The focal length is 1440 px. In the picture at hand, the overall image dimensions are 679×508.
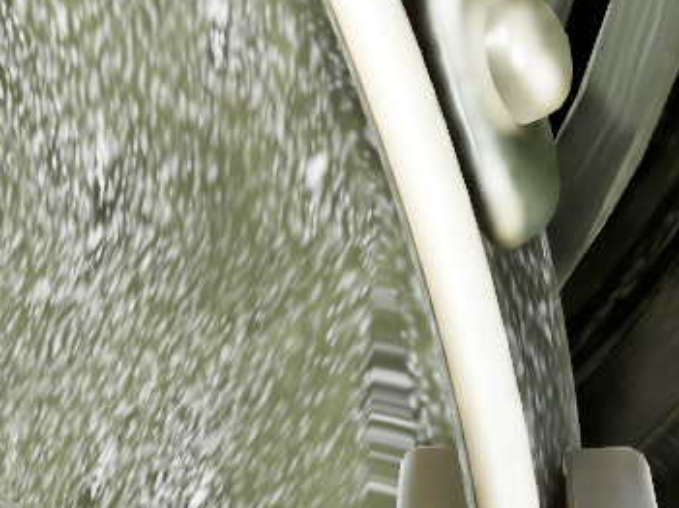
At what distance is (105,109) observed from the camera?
153mm

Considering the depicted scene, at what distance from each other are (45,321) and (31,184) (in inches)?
0.63

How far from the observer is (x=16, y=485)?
0.177 m

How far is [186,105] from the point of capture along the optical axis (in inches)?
5.79

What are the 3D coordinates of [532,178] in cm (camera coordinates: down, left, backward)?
(-0.5, -1.4, -10.2)

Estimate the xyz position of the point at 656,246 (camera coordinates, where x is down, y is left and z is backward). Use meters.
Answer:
(-0.001, -0.034, -0.151)

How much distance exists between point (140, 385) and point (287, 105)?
0.039 m

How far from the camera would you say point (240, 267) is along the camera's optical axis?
149 millimetres

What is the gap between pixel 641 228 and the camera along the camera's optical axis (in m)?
0.153

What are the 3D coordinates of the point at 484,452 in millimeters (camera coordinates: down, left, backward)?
(13, -9, -90)

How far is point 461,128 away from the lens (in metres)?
0.096

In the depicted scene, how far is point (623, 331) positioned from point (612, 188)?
20 millimetres

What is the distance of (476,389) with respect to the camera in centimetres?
8.9

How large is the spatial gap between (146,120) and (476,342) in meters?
0.070

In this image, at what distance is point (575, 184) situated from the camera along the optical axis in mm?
135

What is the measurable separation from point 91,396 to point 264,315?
28 mm

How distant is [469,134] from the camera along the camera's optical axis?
9.6 centimetres
